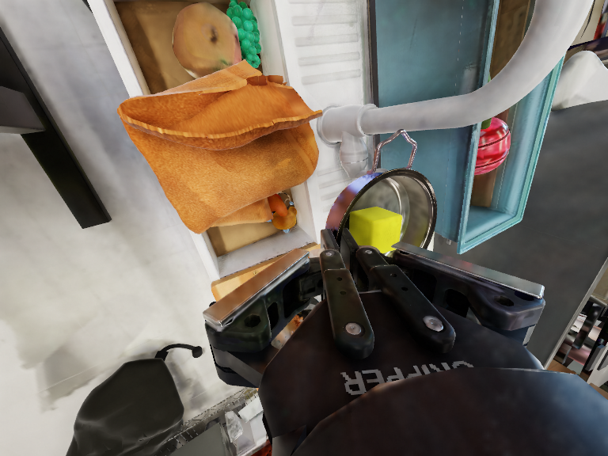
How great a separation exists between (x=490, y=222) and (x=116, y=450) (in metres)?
1.28

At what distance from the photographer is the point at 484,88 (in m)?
0.13

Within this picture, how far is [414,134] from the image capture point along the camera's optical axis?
0.22 meters

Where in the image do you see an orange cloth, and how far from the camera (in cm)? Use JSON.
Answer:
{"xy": [209, 125], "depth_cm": 20.0}

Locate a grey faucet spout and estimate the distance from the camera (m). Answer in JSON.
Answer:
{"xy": [556, 40], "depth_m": 0.103}

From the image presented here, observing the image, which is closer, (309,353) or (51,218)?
(309,353)

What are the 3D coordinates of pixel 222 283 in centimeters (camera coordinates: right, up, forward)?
(-11.1, -7.6, 30.4)

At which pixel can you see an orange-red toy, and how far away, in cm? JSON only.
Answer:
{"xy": [273, 200], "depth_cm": 34.7}

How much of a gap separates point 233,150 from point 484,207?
0.955ft

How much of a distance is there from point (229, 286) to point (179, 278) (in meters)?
0.66

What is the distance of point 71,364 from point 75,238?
472 mm

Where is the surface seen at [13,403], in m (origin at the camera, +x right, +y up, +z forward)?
(-0.966, -0.584, 0.747)

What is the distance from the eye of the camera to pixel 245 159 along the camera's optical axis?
9.51 inches

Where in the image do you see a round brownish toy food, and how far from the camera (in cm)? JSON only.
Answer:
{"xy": [207, 40], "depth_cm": 24.6}

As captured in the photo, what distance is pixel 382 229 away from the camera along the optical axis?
16.3 centimetres

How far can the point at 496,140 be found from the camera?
191mm

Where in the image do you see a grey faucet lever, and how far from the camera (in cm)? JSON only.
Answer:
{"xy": [353, 153], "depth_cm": 25.3}

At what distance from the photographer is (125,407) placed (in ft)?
2.37

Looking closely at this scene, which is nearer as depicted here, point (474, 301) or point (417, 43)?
point (474, 301)

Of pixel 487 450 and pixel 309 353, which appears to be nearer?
pixel 487 450

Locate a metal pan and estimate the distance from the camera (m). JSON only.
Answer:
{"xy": [389, 188], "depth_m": 0.193}

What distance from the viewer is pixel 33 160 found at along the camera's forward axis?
59.0 centimetres

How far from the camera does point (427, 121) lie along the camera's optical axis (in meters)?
0.17
